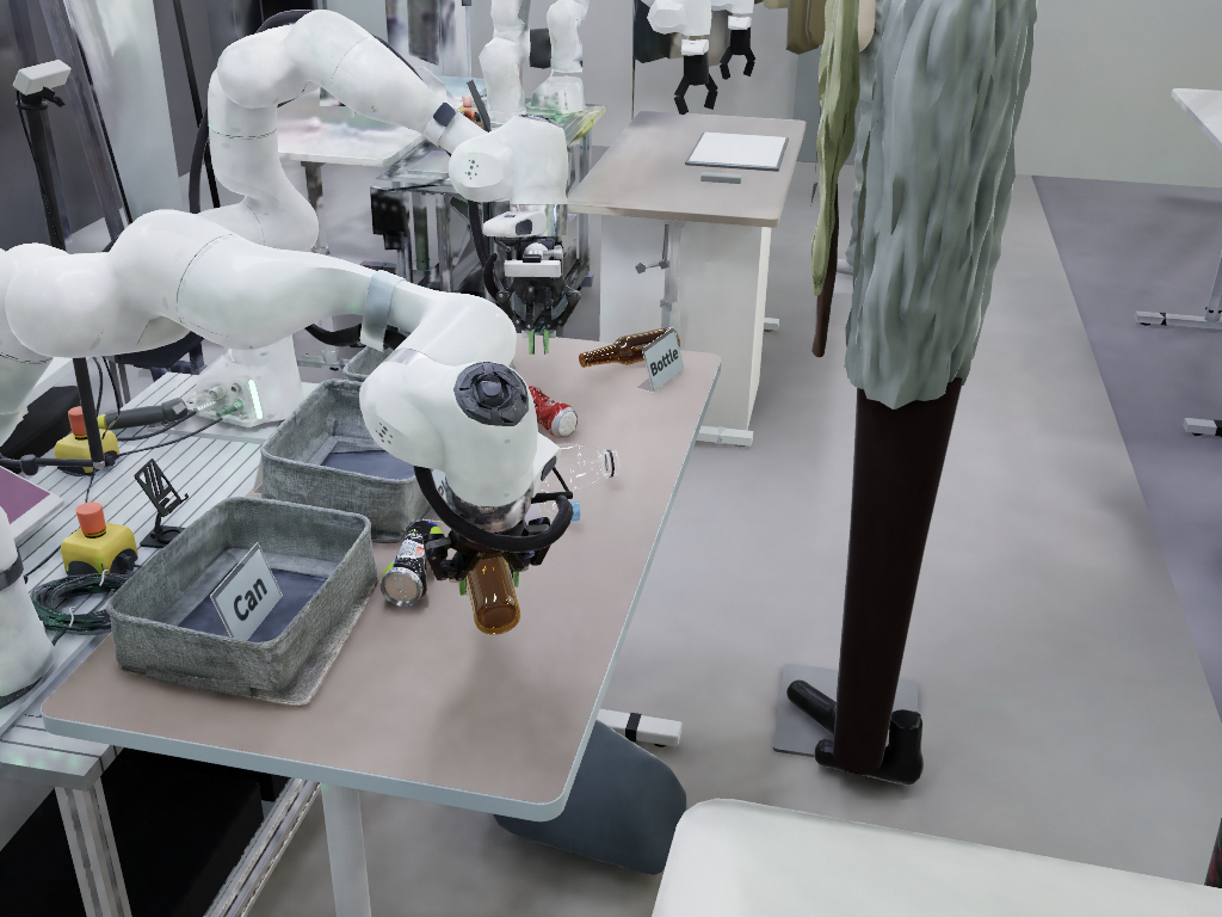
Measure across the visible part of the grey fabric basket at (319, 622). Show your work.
True size ≈ 27.0 cm
Edges: (132, 575), (360, 616)
Size in pixels = sqrt((360 - 132)^2 + (616 - 575)^2) = 232 px
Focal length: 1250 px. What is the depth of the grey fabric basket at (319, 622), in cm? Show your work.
Depth = focal length * true size / size in pixels = 1250 * 27.0 / 232 = 145.5 cm
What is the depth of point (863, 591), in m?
2.293
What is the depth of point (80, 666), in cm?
146.3
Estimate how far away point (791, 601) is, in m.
3.128
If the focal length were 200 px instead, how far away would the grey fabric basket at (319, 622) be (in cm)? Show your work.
Depth = focal length * true size / size in pixels = 200 * 27.0 / 232 = 23.3 cm
